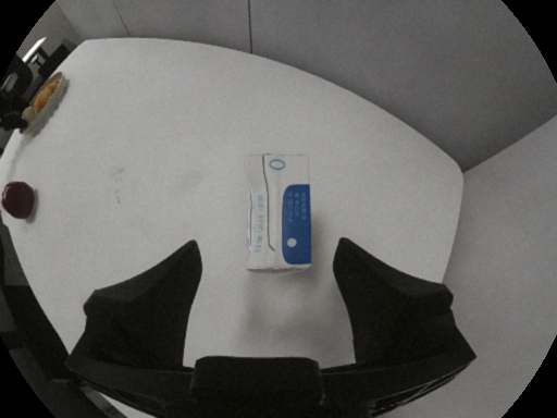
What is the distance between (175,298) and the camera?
0.262ft

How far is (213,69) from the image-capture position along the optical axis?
27.0 centimetres

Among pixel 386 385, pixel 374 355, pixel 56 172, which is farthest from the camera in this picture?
pixel 56 172

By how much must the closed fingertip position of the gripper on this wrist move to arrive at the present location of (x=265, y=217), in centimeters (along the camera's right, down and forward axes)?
(0.0, -2.1, -0.9)

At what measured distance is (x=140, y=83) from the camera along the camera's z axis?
0.873ft

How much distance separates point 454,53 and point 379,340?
26.8cm

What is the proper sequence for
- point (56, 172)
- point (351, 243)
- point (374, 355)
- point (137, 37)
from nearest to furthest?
1. point (374, 355)
2. point (351, 243)
3. point (56, 172)
4. point (137, 37)

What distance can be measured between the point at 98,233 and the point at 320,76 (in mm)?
385

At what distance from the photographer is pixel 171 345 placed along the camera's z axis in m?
0.07

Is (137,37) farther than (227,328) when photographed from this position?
Yes

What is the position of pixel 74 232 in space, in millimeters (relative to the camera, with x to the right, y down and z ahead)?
(-298, 34, 203)

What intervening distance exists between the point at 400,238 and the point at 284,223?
17.7cm

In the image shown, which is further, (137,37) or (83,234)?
(137,37)

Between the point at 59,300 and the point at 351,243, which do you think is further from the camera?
the point at 59,300

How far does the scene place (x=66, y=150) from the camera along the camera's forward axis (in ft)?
0.77

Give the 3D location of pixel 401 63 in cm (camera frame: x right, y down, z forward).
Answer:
(14.8, -17.4, 17.9)

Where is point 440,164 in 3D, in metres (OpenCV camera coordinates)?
(0.237, -0.065, 0.241)

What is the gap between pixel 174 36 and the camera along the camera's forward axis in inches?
11.61

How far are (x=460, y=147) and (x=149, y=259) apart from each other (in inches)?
17.44

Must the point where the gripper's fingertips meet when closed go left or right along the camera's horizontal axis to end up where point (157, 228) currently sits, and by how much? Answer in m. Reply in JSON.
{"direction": "left", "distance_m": 0.131}

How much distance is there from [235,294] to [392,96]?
1.034 feet

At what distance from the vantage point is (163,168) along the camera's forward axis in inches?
8.97

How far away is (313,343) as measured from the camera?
186mm

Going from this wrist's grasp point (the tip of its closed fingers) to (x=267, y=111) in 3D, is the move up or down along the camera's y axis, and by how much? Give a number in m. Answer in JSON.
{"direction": "up", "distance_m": 0.150}

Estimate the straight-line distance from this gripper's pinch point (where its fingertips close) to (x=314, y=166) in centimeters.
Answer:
14.2

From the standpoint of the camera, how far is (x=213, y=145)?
236mm

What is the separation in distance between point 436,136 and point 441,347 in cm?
30.5
